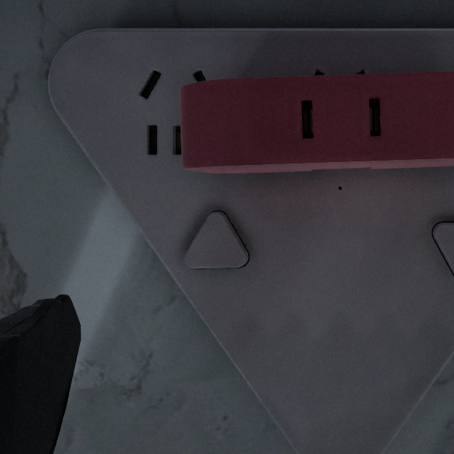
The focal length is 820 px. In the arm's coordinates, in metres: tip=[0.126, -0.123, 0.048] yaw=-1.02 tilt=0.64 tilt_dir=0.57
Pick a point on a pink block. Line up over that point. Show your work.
Pink block: at (360, 115)
Going straight down, the gripper lands at: (319, 210)
Offset right in the picture ~ 0.009 m
Offset up in the picture ~ 0.031 m
Picture right, in the arm's axes = (cos(yaw), sin(yaw)) = (cos(-1.02), sin(-1.02)) = (0.523, -0.852)
Picture up, in the arm's axes = (-sin(yaw), cos(yaw)) = (0.852, 0.523)
Move = offset right * picture right + offset up * picture up = 0.009 * (0.523, -0.852) + 0.031 * (0.852, 0.523) = (0.031, 0.009) m
Target = tip + move = (0.126, -0.123) + (0.031, 0.009) = (0.157, -0.114) m
Distance to move = sqrt(0.031**2 + 0.009**2) = 0.032 m
Already lined up (within 0.02 m)? 0.032 >= 0.02, so no
